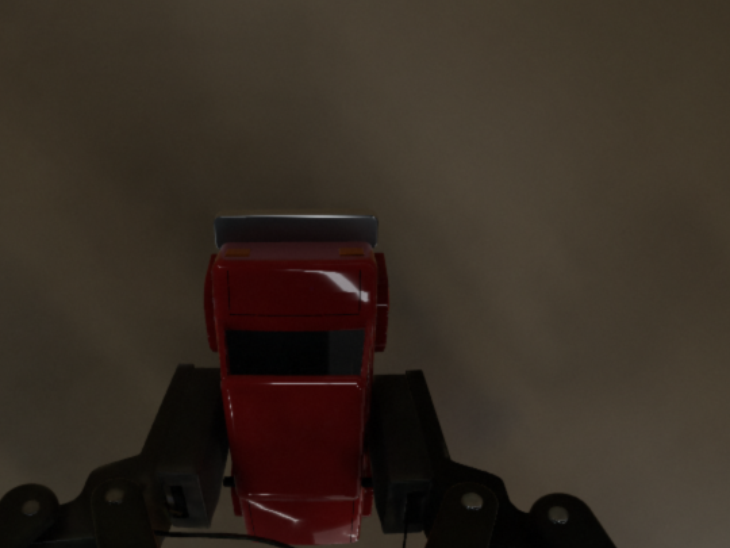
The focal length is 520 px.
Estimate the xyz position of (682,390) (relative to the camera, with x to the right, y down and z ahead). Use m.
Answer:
(0.194, 0.068, 0.273)

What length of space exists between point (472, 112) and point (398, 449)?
5.51 inches

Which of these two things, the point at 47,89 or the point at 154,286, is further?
the point at 154,286

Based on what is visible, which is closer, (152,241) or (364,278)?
(364,278)

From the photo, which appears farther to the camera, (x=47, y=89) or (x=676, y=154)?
(x=676, y=154)

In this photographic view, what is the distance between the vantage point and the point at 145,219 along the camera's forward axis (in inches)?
8.18

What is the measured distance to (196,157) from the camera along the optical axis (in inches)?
7.88

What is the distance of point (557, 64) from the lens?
19.7cm

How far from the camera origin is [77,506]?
0.302ft

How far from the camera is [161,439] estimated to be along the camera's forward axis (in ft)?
0.38

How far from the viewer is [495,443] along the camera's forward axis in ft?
0.89

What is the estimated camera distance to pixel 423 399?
0.14 metres

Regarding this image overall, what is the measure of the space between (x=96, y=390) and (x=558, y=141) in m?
0.25

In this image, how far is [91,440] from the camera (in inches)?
9.88

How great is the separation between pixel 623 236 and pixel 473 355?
0.306 ft

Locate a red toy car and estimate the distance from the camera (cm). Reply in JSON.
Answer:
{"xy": [298, 337], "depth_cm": 12.1}

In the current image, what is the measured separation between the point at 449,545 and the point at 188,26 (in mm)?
193

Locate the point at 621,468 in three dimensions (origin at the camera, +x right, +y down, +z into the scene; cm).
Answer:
(16.7, 12.2, 29.3)
